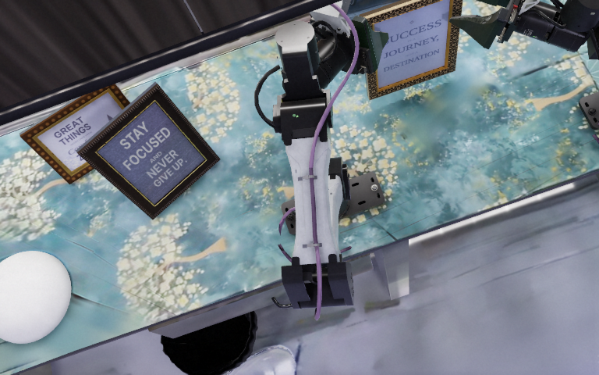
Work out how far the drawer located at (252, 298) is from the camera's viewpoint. 125.9 centimetres
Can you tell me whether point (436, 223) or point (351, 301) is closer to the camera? point (351, 301)
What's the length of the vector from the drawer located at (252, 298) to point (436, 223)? 39.7 centimetres
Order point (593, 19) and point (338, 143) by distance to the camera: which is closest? point (593, 19)
